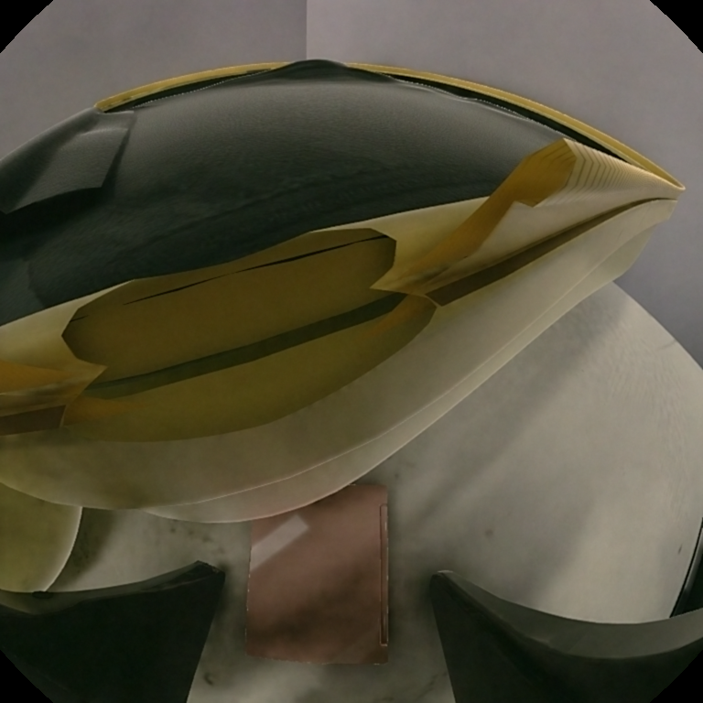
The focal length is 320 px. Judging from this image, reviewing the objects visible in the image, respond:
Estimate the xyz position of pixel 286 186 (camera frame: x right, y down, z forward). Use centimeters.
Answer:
(-1.5, -3.7, 6.3)

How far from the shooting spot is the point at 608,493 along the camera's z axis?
12.0cm

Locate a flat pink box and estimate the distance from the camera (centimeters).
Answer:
(335, 577), 9.4 centimeters

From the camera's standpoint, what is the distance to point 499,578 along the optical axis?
10.2 cm

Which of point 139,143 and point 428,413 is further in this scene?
point 139,143

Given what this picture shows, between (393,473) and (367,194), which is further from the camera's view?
(393,473)

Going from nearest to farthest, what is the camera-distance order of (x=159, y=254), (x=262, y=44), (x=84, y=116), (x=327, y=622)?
1. (x=159, y=254)
2. (x=327, y=622)
3. (x=84, y=116)
4. (x=262, y=44)

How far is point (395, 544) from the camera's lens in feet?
0.370

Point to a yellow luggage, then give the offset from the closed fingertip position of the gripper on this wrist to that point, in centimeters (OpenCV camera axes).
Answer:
[268, 306], offset (0.5, -8.2, -7.4)

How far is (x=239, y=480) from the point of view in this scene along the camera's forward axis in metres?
0.022

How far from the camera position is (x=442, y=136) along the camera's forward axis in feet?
0.327

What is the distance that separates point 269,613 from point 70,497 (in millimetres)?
106

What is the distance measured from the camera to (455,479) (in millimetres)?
129

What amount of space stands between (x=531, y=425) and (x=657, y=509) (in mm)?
111

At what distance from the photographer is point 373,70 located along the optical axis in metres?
0.314

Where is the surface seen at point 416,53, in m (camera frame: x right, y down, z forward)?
(0.084, -0.382, 0.274)

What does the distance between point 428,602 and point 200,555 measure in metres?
0.096

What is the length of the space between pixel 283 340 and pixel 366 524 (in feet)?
0.302

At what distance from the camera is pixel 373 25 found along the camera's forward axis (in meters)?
0.275
